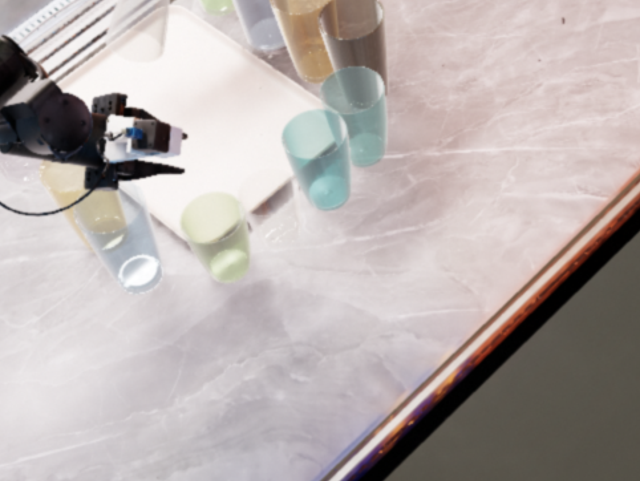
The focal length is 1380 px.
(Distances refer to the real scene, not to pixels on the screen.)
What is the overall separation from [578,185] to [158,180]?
0.534m

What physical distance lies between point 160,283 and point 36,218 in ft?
0.695

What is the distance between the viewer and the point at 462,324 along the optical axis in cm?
158.8

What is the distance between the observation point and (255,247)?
5.569 ft

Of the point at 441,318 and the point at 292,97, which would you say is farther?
the point at 292,97

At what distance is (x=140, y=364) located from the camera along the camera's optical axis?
5.316 feet

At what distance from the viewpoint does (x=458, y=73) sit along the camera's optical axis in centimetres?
181.5

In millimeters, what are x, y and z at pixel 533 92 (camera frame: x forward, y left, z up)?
(1774, -275, 191)

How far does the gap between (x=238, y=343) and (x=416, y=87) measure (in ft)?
1.439

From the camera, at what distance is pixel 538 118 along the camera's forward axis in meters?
1.746

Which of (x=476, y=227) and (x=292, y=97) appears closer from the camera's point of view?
(x=476, y=227)

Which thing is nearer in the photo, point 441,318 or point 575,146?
point 441,318

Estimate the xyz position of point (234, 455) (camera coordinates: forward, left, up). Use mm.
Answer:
(1529, 95, -238)

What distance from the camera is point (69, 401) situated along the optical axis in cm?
160.5

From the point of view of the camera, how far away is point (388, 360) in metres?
1.573

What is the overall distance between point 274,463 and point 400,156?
17.58 inches

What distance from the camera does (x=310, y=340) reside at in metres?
1.603
